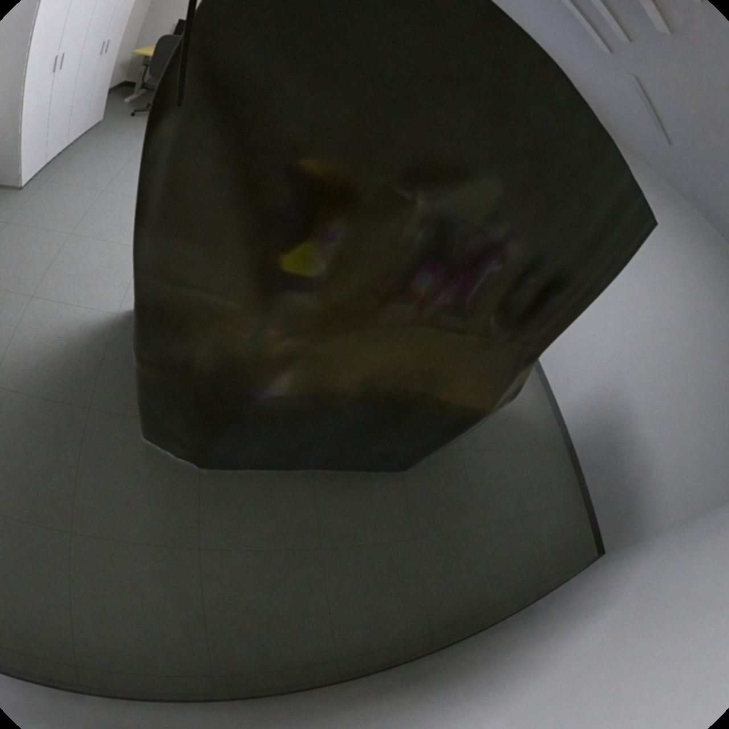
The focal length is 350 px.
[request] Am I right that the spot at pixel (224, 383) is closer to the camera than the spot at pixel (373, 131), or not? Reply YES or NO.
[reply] NO
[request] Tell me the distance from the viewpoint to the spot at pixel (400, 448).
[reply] 1.75 m
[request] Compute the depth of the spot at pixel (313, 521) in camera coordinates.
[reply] 1.62 m
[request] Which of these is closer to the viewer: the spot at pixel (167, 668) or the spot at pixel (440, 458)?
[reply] the spot at pixel (167, 668)
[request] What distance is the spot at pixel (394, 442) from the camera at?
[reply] 1.67 m
